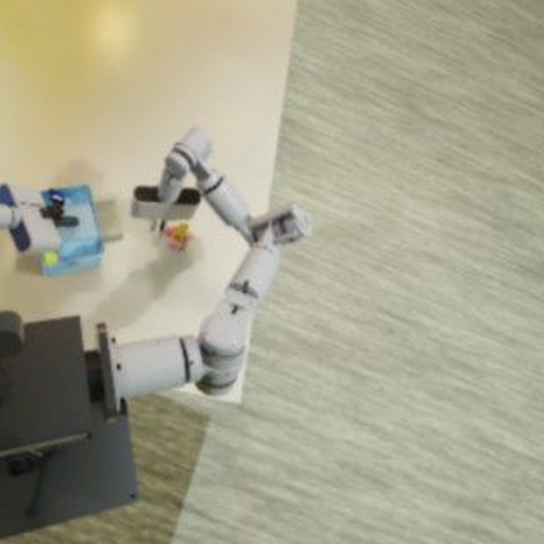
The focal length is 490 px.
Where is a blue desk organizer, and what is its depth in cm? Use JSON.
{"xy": [103, 220], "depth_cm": 128.2}
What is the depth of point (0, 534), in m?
1.38
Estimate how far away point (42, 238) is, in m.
1.04
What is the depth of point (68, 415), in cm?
72.3
